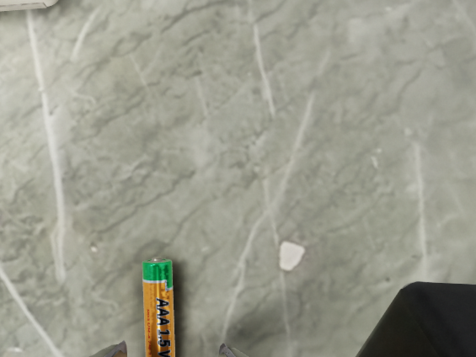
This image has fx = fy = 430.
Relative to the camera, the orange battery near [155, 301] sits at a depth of 142 millimeters.
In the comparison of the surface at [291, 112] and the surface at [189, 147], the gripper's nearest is the surface at [189, 147].
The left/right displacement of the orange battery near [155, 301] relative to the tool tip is 5 millimeters to the left.
